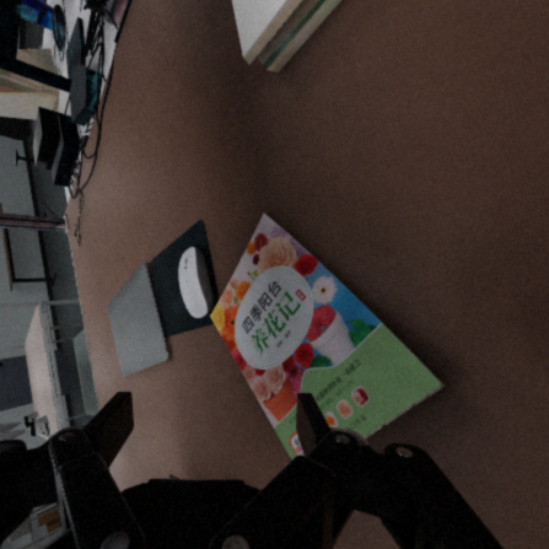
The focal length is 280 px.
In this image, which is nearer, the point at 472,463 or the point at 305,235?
the point at 472,463

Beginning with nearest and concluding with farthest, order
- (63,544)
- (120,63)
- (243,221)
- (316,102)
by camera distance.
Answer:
(63,544) → (316,102) → (243,221) → (120,63)

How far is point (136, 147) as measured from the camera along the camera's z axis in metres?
0.593

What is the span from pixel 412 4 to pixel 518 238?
0.628 ft

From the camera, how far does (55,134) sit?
87.5 centimetres

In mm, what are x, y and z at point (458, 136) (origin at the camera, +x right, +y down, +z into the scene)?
(122, -90, 240)

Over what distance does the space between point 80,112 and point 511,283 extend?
998 mm

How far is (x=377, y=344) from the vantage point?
24.9 cm

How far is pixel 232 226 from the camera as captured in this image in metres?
0.397

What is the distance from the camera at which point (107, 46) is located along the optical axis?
2.306 feet

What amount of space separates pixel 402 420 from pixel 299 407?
6.52 inches

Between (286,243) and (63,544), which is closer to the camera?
(63,544)

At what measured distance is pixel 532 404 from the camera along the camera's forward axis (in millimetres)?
205

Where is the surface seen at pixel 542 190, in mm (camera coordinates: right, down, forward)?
(156, -45, 211)

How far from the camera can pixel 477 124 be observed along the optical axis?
23.4 cm

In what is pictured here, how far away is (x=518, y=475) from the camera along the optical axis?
0.673ft

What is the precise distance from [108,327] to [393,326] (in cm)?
81.6
